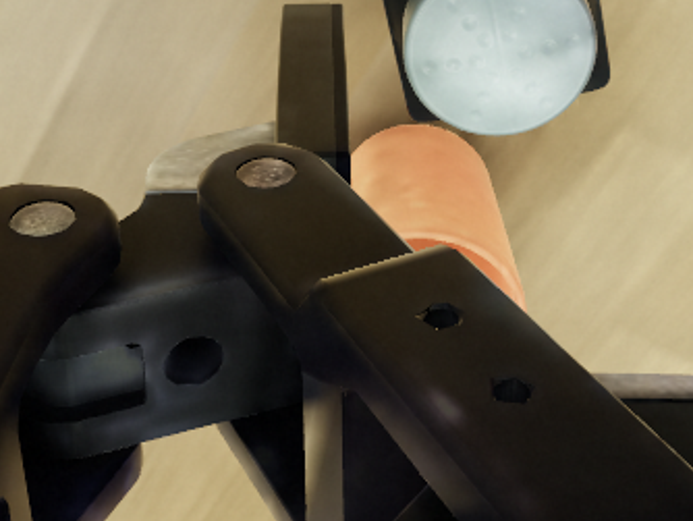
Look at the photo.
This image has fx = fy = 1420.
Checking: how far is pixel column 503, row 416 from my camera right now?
about 87 mm
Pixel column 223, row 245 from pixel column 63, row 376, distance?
about 18 mm
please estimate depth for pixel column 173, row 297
about 117 mm
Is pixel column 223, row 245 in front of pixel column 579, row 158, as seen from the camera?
yes
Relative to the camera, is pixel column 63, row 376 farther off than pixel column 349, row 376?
yes
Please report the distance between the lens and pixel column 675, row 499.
about 81 mm
